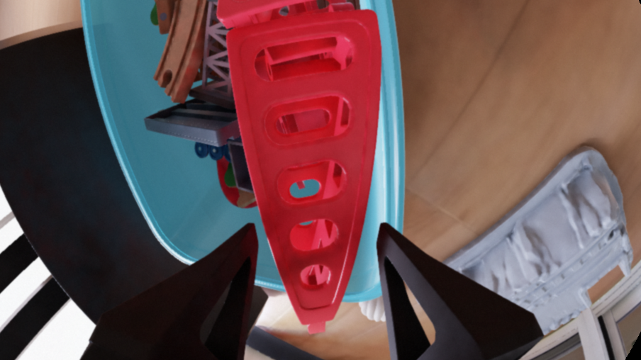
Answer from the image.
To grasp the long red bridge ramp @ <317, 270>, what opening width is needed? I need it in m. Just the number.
0.039
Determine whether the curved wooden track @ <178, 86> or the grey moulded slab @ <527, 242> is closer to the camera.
curved wooden track
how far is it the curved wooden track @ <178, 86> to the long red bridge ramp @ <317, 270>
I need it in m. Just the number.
0.156
